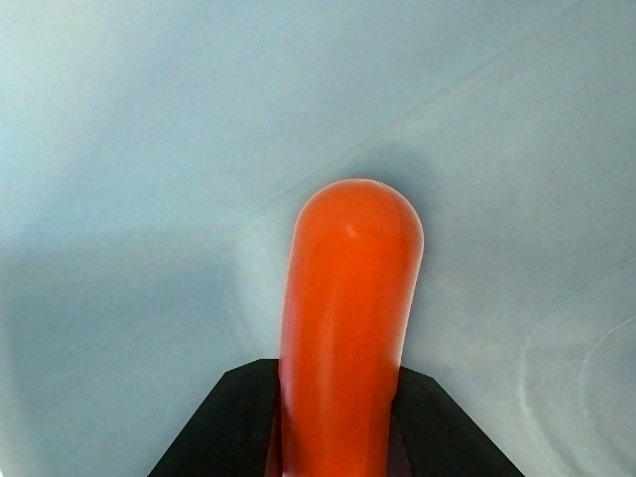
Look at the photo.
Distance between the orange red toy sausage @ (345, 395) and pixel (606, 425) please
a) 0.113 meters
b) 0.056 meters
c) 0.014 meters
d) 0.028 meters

b)

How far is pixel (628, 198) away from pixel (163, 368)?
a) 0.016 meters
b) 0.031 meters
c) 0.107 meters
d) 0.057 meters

c)

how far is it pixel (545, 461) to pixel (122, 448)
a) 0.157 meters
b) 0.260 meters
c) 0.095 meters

c)

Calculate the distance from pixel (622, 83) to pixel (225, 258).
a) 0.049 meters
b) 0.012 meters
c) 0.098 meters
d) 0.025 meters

c)

